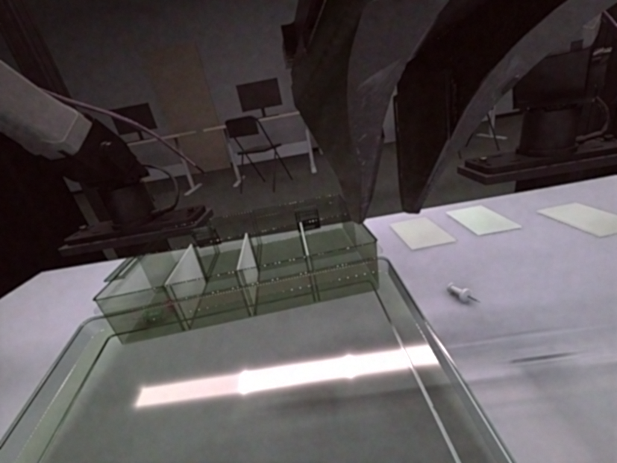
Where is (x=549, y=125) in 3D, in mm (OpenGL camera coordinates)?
(317, 140, -368)

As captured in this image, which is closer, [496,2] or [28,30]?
[496,2]

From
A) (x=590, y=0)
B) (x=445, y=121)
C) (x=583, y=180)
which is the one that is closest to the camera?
(x=590, y=0)

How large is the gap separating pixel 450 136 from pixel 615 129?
5.078 ft

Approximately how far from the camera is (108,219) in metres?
1.214

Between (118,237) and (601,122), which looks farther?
(601,122)

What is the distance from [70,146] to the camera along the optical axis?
32.5 cm

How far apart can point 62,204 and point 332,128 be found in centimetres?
155.2

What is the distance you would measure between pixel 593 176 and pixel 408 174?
1560 mm

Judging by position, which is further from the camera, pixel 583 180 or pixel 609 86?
pixel 583 180

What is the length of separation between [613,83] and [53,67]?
2.089 m

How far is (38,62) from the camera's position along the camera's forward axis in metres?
0.977

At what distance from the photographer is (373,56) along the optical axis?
0.250ft

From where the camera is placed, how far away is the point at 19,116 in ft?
0.946

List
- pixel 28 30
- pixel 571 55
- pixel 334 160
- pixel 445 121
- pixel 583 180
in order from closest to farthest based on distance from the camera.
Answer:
pixel 445 121
pixel 334 160
pixel 571 55
pixel 28 30
pixel 583 180

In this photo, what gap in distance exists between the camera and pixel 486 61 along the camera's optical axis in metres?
0.097

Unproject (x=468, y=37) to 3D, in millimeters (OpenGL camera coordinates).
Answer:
(59, 71, -102)

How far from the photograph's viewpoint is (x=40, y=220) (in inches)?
43.54

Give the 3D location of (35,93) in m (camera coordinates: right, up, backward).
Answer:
(-0.294, 0.149, -0.302)

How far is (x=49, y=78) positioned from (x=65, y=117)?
1036mm

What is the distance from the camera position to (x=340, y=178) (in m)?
0.159

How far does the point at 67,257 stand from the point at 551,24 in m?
1.573

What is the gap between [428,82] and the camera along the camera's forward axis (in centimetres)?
12.6
